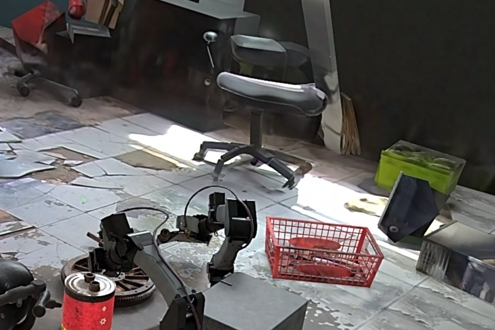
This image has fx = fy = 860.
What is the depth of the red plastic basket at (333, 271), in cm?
322.5
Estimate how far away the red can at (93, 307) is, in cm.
256.2
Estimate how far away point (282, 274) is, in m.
3.176
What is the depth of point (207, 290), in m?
2.529
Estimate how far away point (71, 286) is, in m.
2.537
